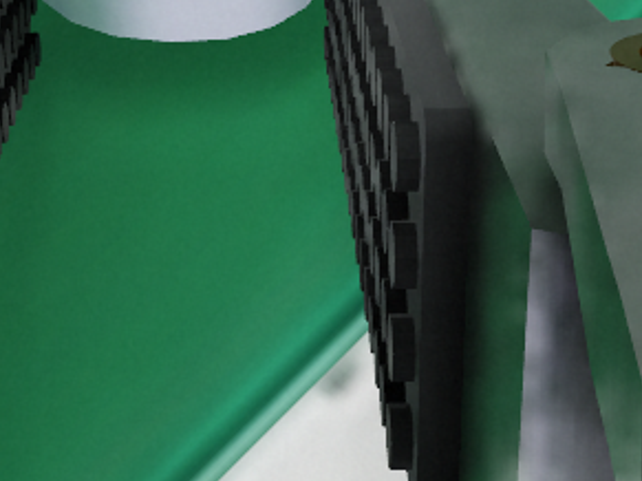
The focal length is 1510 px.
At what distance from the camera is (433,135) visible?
64 millimetres

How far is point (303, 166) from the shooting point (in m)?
0.142

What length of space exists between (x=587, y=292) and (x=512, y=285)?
13 mm

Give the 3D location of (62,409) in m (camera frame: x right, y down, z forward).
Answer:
(-0.022, 0.014, 0.128)

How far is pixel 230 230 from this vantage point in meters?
0.138

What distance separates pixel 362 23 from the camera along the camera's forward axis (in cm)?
8.5

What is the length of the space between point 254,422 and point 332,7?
0.035m

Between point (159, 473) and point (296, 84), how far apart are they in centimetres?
4.2

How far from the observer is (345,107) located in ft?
0.341

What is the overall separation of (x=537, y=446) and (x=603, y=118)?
1.3cm

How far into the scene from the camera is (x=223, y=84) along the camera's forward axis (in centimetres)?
14.6

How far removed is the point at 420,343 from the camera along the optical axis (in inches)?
2.67

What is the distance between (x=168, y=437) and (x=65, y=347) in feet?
0.041

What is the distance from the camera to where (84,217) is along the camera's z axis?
0.138m

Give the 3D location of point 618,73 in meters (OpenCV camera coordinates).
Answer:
(0.010, -0.006, 0.051)

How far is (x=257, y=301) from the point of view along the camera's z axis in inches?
5.28

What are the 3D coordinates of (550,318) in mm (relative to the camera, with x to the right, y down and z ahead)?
(8, 3, 51)
